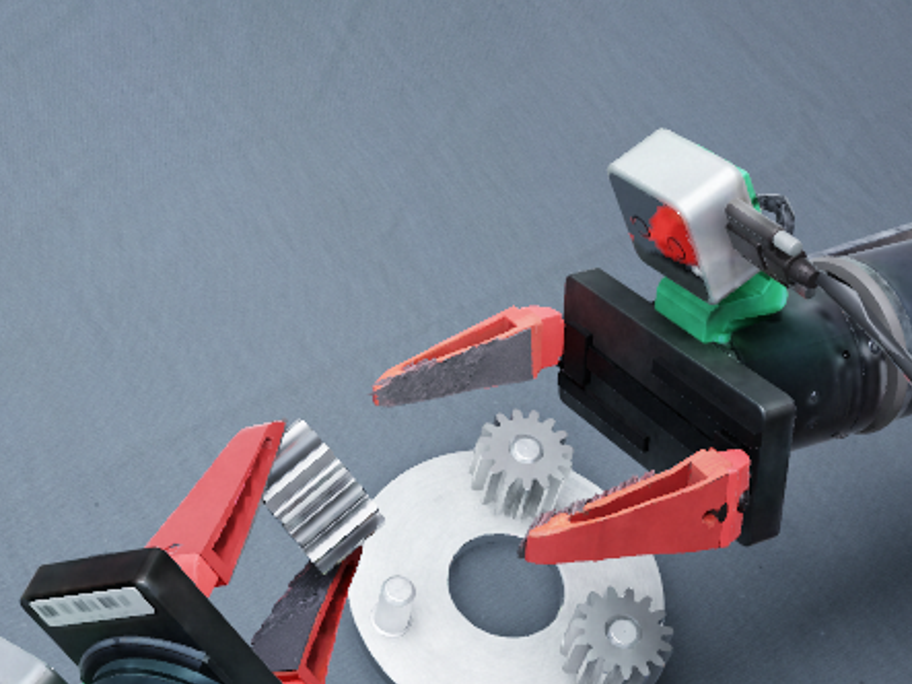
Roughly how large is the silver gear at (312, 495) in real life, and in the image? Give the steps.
Real size ~ 3.8 cm
Endpoints: (278, 455), (357, 547)
Size in the image = sqrt((357 - 278)**2 + (547 - 455)**2) = 121 px
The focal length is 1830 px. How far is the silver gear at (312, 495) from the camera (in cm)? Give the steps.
Distance = focal length * real size / size in the image = 1830 * 3.8 / 121 = 57.5 cm
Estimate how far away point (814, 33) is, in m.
1.031
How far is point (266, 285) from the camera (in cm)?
87.8
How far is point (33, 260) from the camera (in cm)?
87.2
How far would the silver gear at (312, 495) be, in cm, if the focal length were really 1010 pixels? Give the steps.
Distance = focal length * real size / size in the image = 1010 * 3.8 / 121 = 31.7 cm
